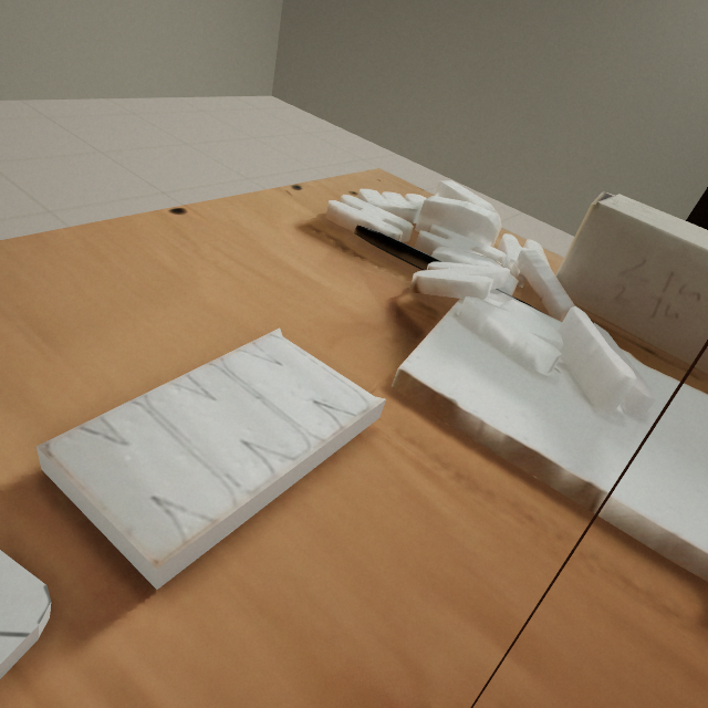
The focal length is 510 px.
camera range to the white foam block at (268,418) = 20.6 cm.
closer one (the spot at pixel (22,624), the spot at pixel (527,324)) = The spot at pixel (22,624).
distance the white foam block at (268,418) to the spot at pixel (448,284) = 16.4 cm.
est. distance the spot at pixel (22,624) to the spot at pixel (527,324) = 25.6 cm.
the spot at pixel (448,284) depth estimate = 32.2 cm.
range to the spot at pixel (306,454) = 19.7 cm.
